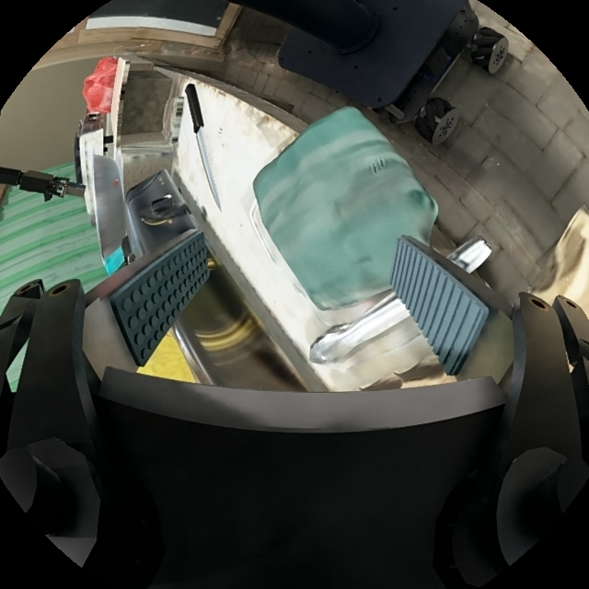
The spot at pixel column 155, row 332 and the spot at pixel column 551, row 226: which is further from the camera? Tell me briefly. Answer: It's the spot at pixel column 551, row 226.
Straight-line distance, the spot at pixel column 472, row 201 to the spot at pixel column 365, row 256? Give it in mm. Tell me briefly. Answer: I'd say 649 millimeters.
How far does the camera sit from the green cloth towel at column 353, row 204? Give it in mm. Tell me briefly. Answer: The depth is 150 millimeters.
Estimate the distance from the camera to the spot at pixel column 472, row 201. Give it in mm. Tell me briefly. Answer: Looks like 532 millimeters.
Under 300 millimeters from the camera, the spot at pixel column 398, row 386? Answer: Yes
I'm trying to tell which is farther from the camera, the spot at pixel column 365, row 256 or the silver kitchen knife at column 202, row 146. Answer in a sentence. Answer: The silver kitchen knife at column 202, row 146 lies farther out.
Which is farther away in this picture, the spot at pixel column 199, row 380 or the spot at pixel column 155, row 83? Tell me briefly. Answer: the spot at pixel column 155, row 83
